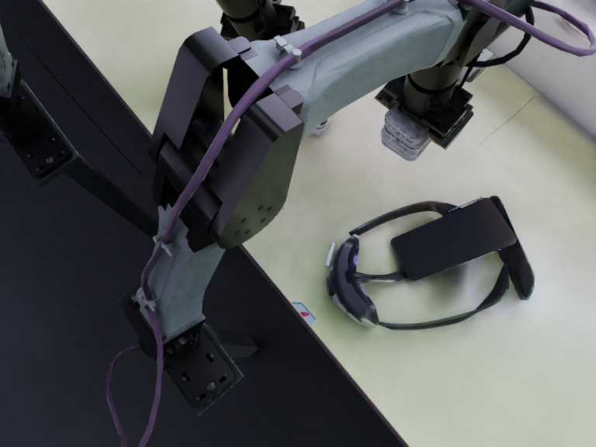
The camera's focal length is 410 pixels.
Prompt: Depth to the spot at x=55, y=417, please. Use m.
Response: 1.29

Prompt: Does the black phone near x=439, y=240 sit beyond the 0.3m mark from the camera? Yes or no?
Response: Yes.

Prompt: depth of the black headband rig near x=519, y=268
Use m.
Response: 0.60

